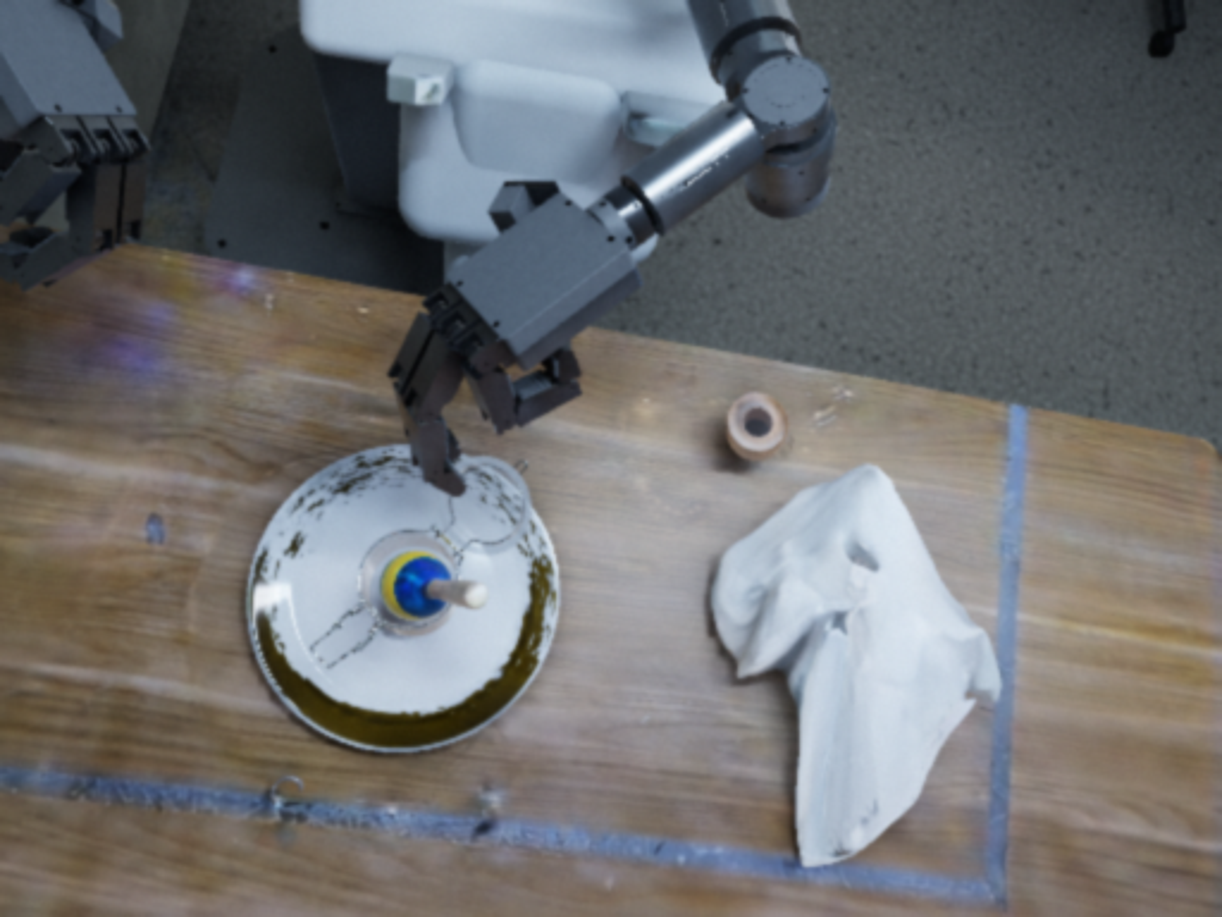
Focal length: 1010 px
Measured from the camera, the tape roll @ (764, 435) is 89.3 cm away.
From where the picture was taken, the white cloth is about 84.4 cm away.
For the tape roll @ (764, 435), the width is 5.6 cm.
